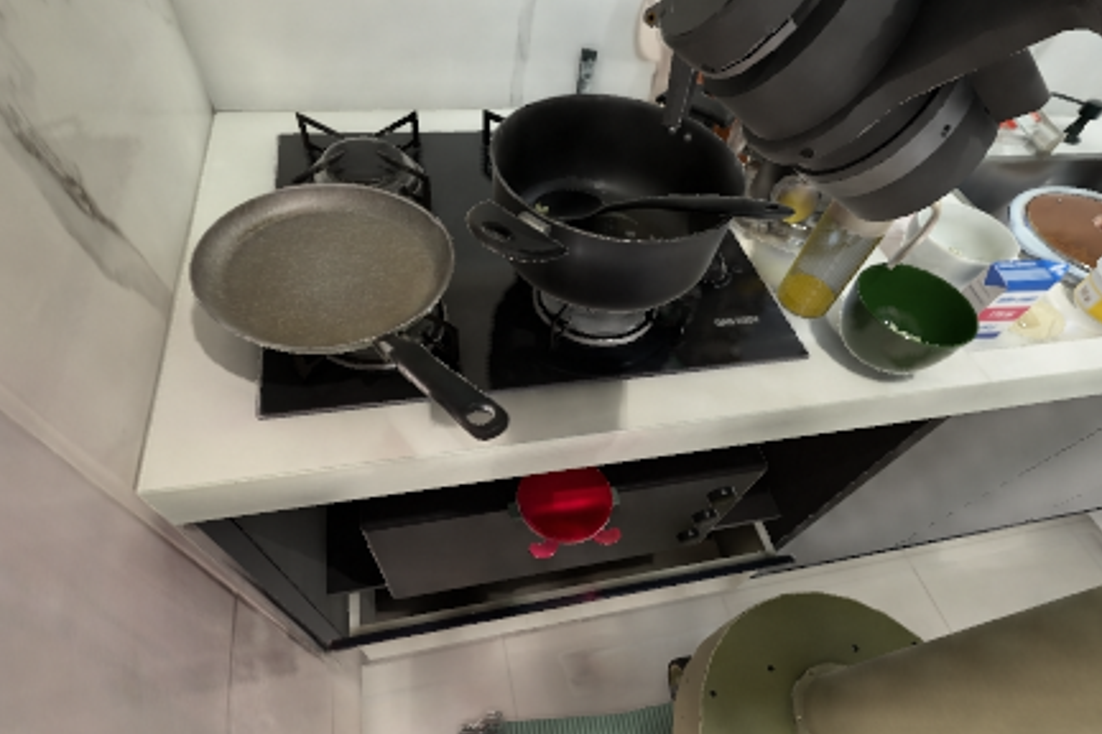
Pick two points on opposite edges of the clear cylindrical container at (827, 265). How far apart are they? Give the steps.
Real size: about 10.4 cm
Endpoints: (796, 315), (849, 232)
Apparent size = sqrt((849 - 796)^2 + (315 - 232)^2) = 98 px
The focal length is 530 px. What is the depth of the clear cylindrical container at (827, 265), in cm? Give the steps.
Distance = focal length * real size / apparent size = 530 * 10.4 / 98 = 56.2 cm
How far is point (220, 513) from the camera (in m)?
0.479
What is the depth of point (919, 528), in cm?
115.1
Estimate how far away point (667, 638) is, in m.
1.365
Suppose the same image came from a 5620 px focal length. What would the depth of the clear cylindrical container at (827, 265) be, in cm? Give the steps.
Distance = focal length * real size / apparent size = 5620 * 10.4 / 98 = 596.4 cm
